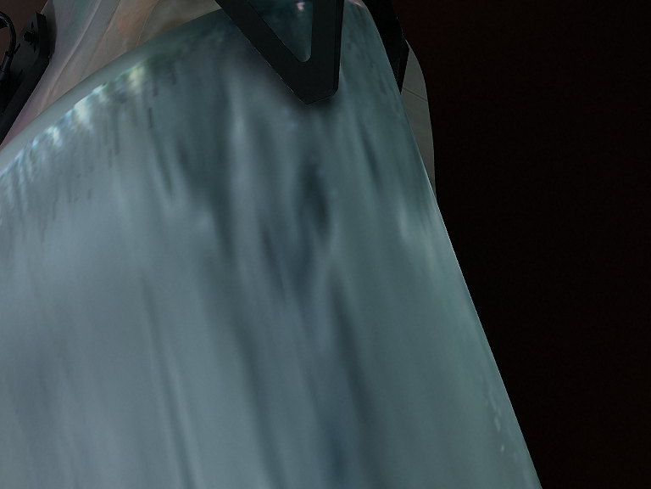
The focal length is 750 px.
**Question:** I want to know how far the spot at (x=112, y=118) is from the camera. Report lengths in cm. Digits only.
**Answer:** 32.4

**Question:** Let me know the depth of the spot at (x=34, y=39). Report lengths in cm. Digits only.
**Answer:** 73.2

**Question:** How far is the spot at (x=116, y=353) located from the spot at (x=336, y=301)? Report lengths in cm. Digits only.
**Answer:** 8.5

**Question:** Depth estimate for the spot at (x=523, y=427), please. Report lengths in cm. Digits only.
**Answer:** 74.8

**Question:** From where this photo was taken, how far away is the spot at (x=62, y=439)? Report lengths in cm. Digits only.
**Answer:** 27.8

